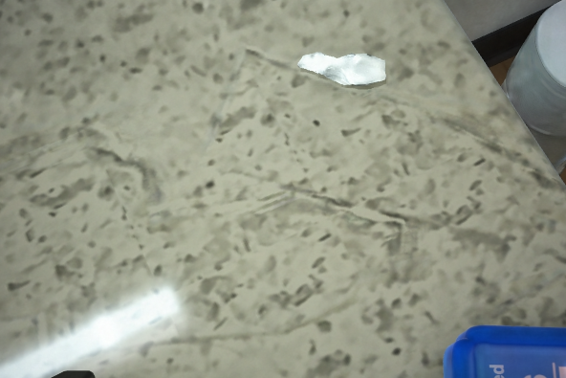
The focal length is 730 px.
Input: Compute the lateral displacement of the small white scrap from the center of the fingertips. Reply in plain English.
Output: About 1.8 centimetres right, I think.
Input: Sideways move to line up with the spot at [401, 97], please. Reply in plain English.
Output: My estimate is 2.8 centimetres right.
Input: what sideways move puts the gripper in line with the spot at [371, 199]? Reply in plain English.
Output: Something like 1.8 centimetres right.
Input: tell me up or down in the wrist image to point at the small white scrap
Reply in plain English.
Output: Looks like up.
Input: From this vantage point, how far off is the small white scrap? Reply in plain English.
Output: Its depth is about 21.7 centimetres.
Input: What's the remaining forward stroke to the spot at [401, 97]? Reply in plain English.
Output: 11.9 centimetres or so.
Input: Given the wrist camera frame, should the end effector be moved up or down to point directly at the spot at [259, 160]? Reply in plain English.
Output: Direction: up.
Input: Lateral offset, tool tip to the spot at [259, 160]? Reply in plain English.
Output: That's 1.4 centimetres left.
